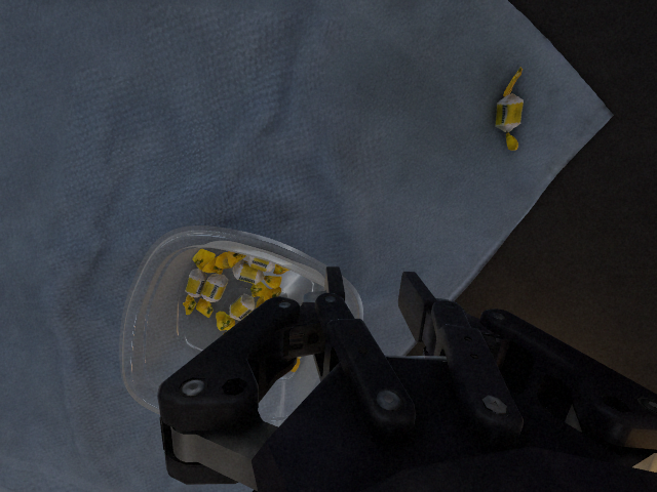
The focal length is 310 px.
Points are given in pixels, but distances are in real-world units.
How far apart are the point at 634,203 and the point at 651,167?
3.0cm

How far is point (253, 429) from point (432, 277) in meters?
0.233

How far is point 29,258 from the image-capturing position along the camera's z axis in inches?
10.16

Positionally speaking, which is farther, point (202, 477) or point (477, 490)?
point (202, 477)

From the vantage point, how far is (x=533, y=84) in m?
0.229

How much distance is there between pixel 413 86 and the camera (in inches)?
8.91

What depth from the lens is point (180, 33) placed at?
210 mm

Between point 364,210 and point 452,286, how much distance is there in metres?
0.109

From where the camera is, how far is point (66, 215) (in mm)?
250

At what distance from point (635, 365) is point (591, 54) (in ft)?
1.008

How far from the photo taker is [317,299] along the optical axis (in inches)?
4.90

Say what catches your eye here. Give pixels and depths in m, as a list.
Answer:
- wrapped candy (195, 277): 0.258 m
- sweet (219, 287): 0.261 m

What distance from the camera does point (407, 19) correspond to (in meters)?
0.213

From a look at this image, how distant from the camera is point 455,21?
21.5cm

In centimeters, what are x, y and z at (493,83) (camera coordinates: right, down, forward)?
(12.1, -11.9, 22.8)

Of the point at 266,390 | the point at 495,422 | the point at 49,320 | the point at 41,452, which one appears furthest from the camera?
the point at 41,452

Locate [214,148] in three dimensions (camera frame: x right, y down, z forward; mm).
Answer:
(-86, -74, 234)

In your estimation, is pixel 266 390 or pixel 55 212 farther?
pixel 55 212
